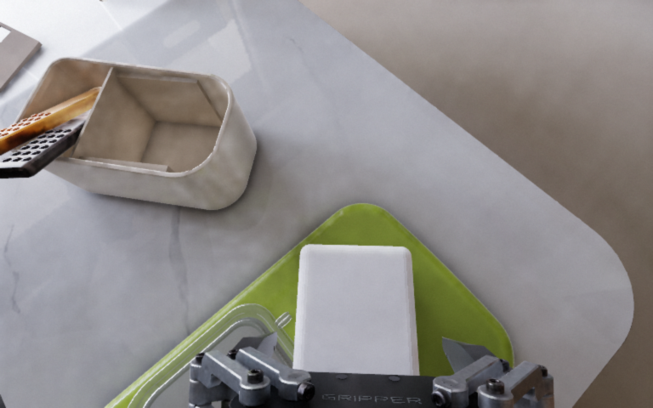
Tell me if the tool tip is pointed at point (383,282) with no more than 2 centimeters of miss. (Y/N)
N.
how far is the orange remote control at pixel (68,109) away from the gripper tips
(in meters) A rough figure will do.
Around 0.37 meters.
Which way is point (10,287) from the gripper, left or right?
Left.
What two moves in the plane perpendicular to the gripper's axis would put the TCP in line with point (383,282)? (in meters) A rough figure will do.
Right: 0.02 meters; up: 0.03 meters.
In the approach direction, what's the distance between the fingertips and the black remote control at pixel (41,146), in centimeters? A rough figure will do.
Around 5 centimeters.
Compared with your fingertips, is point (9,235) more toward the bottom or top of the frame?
Top.
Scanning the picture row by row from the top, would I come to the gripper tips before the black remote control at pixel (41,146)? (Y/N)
N.
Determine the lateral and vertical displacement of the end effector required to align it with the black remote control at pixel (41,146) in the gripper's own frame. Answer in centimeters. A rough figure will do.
Left: 28 centimeters; up: 14 centimeters.
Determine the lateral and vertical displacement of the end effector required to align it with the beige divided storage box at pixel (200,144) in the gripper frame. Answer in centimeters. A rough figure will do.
Left: 19 centimeters; up: 18 centimeters.
